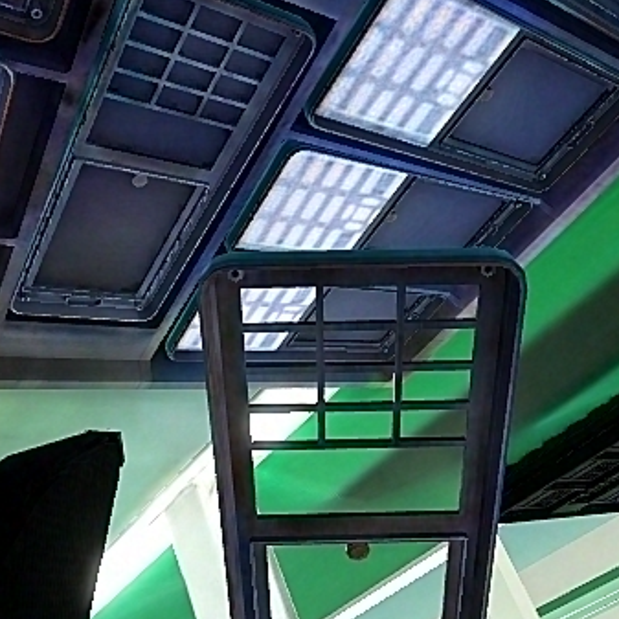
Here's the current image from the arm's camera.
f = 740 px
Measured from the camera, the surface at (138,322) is 29.5 centimeters away.
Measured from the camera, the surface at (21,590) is 7.0 centimeters away.
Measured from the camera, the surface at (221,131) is 24.1 centimeters away.
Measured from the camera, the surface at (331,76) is 23.0 centimeters away.
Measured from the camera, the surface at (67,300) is 27.1 centimeters away.
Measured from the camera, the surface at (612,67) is 27.7 centimeters away.
